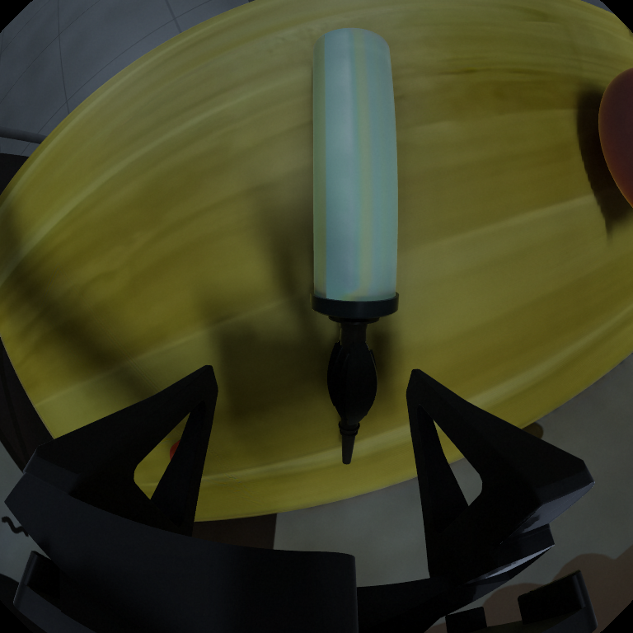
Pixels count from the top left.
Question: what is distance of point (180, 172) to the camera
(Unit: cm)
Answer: Point (180, 172) sits about 17.4 centimeters away.

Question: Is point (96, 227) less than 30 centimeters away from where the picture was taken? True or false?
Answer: true

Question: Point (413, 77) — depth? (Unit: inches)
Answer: 6.0 inches or so.

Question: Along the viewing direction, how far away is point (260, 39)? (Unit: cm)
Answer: 14.4 centimeters or so.

